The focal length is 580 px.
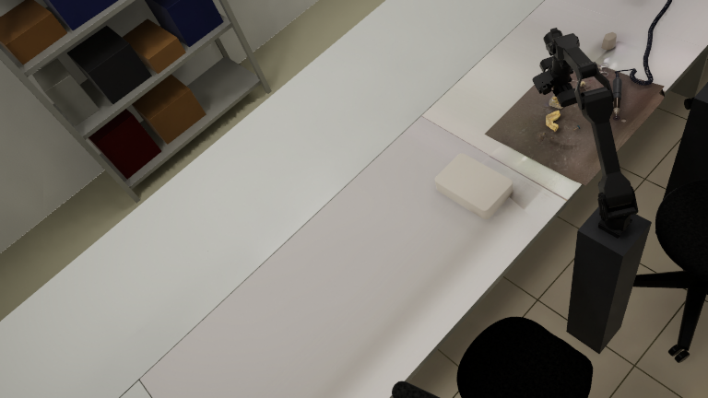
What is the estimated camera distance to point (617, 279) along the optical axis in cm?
168.4

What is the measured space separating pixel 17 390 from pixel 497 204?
160.5cm

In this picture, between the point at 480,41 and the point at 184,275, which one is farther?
the point at 480,41

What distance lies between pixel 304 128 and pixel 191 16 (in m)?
1.229

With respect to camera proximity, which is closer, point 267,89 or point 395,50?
point 395,50

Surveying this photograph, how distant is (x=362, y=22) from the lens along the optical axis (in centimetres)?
246.8

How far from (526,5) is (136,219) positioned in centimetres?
171.2

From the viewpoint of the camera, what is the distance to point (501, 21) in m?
2.253

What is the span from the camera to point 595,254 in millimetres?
1674

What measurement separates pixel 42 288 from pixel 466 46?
5.870ft

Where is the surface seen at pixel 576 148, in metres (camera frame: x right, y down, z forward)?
(0.703, -0.159, 1.817)

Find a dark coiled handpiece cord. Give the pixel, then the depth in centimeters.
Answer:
[646, 61], 193.2 centimeters

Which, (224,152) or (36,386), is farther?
(224,152)

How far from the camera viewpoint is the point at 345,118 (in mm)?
2155

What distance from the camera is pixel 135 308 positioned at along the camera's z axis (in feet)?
6.173

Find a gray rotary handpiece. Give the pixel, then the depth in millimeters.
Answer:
[617, 98], 1863 millimeters

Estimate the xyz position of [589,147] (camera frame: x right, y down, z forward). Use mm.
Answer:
(740, -161, 1807)

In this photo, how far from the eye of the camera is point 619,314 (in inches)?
79.22

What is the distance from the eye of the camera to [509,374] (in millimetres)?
1705
